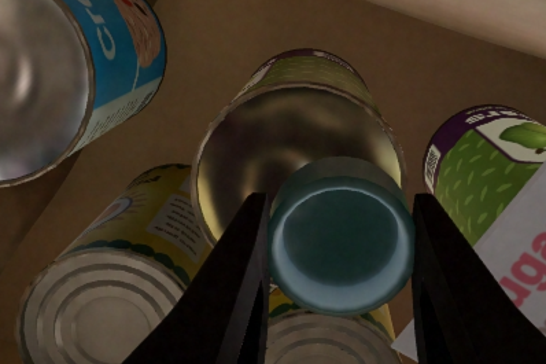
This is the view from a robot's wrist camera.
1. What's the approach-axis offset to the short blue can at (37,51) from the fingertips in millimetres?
64 mm
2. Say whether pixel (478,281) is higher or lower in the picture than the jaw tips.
Lower
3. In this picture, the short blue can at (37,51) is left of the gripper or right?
Left
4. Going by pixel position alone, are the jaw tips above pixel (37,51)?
No
